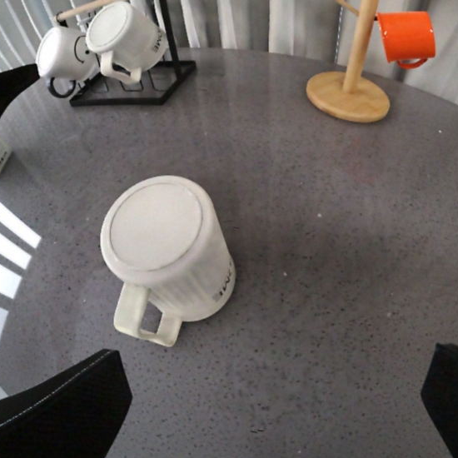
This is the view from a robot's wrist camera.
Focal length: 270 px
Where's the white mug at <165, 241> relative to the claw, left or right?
Easy: left.
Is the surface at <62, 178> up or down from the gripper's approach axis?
To aim directly at the surface at <62, 178>, the end effector must shift, in its own frame, up.
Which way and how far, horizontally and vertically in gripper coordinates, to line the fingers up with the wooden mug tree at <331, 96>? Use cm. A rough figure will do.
Aligning the claw with the wooden mug tree at <331, 96> in gripper coordinates takes 9 centimetres to the right and 19 centimetres up.
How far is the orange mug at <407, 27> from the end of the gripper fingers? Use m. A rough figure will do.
The gap is 0.36 metres.
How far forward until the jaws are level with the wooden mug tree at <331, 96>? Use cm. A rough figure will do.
32 centimetres.
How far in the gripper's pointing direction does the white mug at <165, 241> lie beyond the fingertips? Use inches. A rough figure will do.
3 inches along the approach axis.
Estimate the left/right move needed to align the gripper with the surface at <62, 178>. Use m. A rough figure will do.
For the surface at <62, 178>: 0.29 metres to the left.
